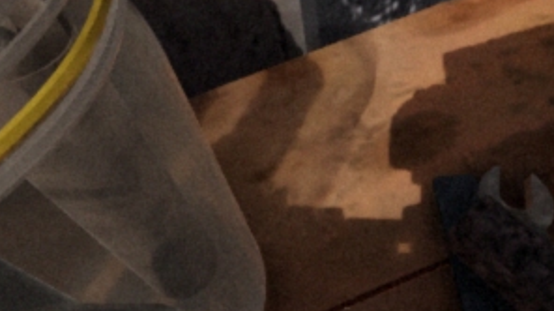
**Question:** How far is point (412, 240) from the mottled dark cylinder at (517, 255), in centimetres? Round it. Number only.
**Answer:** 5

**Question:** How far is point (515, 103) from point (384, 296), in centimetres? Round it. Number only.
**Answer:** 12

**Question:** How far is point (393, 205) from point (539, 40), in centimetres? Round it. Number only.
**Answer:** 13

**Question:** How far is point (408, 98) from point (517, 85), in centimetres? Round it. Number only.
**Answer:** 5

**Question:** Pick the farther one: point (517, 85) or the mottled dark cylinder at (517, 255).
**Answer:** point (517, 85)

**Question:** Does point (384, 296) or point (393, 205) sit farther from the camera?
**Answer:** point (393, 205)

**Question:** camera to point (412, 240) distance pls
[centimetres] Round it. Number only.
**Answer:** 17

